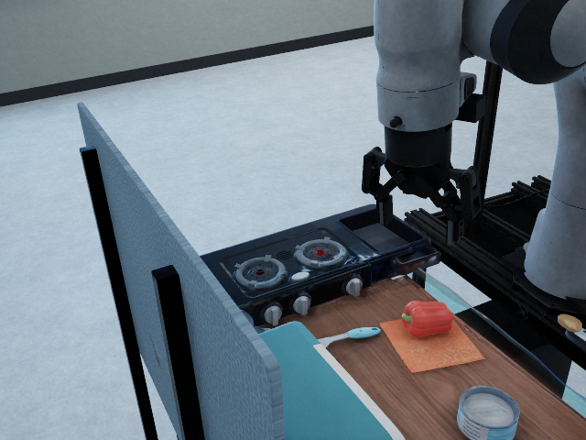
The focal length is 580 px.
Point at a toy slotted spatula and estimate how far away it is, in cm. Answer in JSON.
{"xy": [348, 335], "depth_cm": 83.7}
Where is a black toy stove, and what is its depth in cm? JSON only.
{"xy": [340, 250], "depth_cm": 96.9}
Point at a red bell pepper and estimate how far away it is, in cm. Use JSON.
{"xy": [440, 318], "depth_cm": 82.0}
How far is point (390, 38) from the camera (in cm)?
59.2
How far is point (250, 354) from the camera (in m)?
0.402
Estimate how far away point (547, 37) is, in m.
0.516
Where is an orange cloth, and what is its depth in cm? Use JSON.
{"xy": [446, 344], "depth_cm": 81.9}
